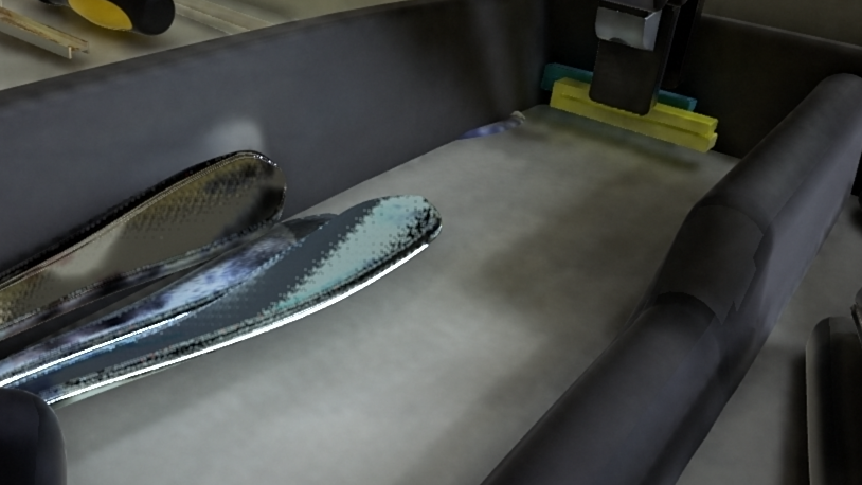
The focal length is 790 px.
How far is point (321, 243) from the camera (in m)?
0.177
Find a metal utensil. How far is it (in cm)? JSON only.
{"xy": [129, 255], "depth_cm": 16.3}
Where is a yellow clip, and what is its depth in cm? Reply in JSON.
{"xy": [702, 126], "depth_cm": 26.5}
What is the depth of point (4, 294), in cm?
13.7
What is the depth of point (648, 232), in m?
0.225
